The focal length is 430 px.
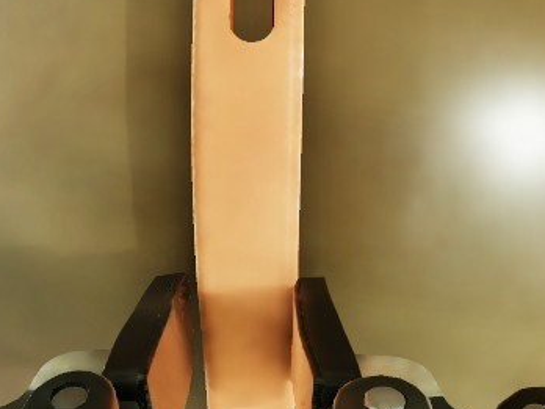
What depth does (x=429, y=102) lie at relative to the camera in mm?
98

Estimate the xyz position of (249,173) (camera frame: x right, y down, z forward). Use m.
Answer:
(-0.004, -0.005, 0.074)

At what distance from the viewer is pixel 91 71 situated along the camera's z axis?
0.300ft

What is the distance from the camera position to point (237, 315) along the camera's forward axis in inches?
3.20

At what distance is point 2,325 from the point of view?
104mm

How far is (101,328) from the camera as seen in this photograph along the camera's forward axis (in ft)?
0.347

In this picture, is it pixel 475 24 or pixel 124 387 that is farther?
pixel 475 24

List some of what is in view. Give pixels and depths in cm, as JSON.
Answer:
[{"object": "orange spatula", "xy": [257, 264], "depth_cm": 7.8}]

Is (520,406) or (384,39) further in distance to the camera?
(384,39)

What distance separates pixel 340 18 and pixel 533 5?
2.22 inches

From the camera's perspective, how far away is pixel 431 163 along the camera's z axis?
10.2cm

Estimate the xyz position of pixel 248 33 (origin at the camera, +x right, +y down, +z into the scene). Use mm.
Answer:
(-5, -39, 92)

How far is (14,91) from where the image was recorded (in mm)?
91

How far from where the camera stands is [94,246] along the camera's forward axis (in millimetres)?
101

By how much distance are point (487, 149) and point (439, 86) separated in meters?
0.021

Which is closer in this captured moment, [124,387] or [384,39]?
[124,387]

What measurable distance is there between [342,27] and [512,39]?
0.155 ft

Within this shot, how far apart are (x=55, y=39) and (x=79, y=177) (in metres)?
0.035
